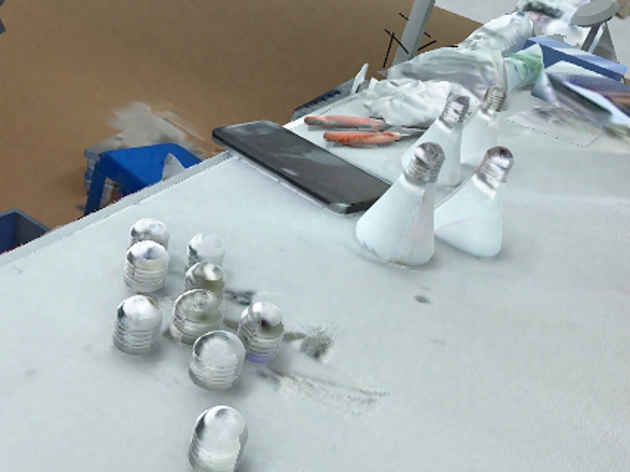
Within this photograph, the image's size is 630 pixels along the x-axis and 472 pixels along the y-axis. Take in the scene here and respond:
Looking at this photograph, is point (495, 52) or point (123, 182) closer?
point (495, 52)

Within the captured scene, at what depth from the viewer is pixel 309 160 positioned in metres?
0.58

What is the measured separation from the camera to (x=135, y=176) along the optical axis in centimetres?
168.3

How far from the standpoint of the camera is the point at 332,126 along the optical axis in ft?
2.34

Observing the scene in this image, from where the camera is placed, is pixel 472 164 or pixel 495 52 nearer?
pixel 472 164

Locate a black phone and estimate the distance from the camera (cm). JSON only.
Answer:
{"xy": [343, 186], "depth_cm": 55.5}

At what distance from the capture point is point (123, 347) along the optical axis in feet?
1.03

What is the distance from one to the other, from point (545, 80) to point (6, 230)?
1601mm

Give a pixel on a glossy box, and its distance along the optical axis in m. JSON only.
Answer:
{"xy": [580, 90], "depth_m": 1.202}

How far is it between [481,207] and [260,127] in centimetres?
25.2

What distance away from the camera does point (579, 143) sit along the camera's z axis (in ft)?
3.29

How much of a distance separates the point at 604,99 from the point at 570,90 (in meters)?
0.07

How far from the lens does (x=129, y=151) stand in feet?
5.92

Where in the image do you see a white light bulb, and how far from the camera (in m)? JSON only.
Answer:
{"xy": [412, 244], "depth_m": 0.475}

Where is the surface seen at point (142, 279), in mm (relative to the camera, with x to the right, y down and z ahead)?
(-109, 28, 357)

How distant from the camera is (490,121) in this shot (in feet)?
2.39

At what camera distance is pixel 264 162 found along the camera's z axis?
0.55 metres

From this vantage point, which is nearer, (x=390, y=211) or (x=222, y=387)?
(x=222, y=387)

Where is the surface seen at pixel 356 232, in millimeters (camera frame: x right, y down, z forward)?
(37, -3, 501)

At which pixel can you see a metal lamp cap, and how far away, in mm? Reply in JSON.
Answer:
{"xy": [230, 428], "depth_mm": 260}
